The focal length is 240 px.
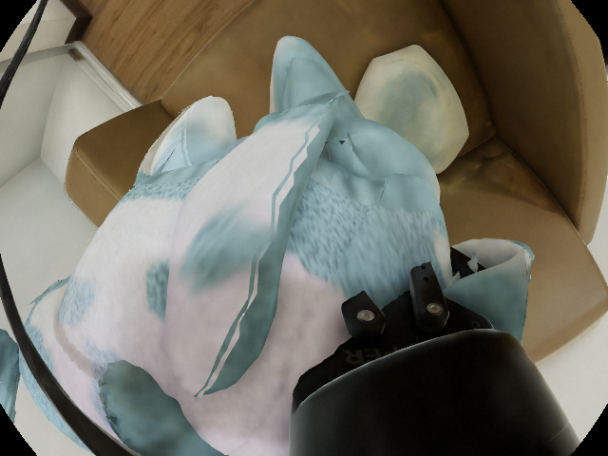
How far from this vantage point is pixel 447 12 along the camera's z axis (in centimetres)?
25.6

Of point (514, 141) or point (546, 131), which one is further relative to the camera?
point (514, 141)

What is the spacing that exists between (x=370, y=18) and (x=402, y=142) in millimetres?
353

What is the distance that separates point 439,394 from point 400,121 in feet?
1.30

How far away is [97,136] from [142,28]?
788mm

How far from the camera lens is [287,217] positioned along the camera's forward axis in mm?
63

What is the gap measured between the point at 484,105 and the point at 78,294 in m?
0.61

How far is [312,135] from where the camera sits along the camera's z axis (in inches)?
2.76

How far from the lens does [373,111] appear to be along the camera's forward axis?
0.35m

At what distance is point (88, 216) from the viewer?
0.883 ft

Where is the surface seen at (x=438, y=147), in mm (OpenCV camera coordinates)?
(243, -145, 375)

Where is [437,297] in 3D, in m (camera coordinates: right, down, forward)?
(0.049, 0.026, 0.077)

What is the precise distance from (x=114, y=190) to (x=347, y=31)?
0.43 m

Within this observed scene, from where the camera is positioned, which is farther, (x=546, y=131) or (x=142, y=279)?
(x=546, y=131)

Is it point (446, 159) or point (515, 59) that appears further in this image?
point (446, 159)

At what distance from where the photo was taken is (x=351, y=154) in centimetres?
10.1

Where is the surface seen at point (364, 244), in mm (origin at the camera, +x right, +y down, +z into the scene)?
(24, 7, 93)

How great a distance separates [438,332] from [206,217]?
0.09 m

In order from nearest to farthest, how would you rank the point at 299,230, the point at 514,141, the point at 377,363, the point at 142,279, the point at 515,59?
the point at 377,363, the point at 142,279, the point at 299,230, the point at 515,59, the point at 514,141

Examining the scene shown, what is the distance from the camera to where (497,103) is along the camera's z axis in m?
0.32

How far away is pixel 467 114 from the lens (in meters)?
0.37

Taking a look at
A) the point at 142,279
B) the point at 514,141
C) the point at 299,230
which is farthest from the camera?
the point at 514,141

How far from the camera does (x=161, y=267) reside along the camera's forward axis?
0.07m
